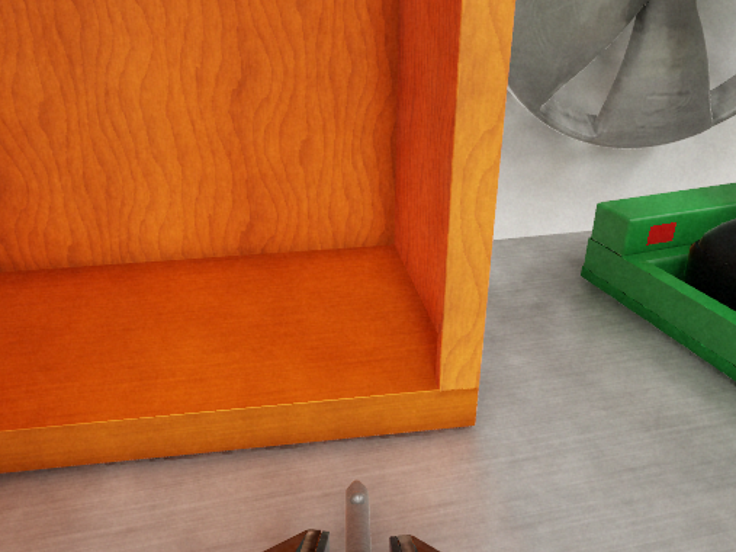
* **nearest to cam (the spot at 37,275|the spot at 613,496):** The spot at 613,496
* **deeper object, the spot at 636,446 vs the spot at 163,262:** The spot at 163,262
* **the spot at 714,26 minus the spot at 195,166 depth:** 0.265m
* **viewer distance to the spot at 31,209:** 0.279m
* **measured distance the spot at 37,275 to the spot at 163,262:** 0.055m
* **the spot at 714,26 to the spot at 613,496 straight line:** 0.492m
